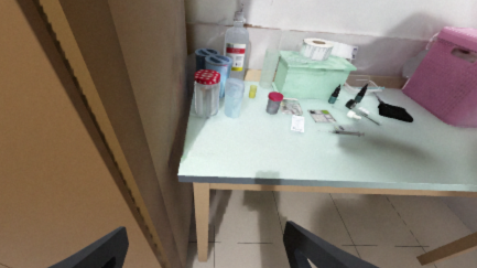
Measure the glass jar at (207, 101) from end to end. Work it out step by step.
Real span ≈ 9.7 cm
Opposite edges: (207, 84), (207, 116)
Apparent span = 116 - 84 = 32 px
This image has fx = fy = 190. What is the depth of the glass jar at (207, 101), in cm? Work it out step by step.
Depth = focal length · real span / apparent span = 190 · 9.7 / 32 = 57.6 cm
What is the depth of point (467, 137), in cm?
60.9
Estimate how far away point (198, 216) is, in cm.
64.7
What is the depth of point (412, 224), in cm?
120.9
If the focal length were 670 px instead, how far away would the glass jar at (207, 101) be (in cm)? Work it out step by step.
Depth = focal length · real span / apparent span = 670 · 9.7 / 32 = 203.1 cm
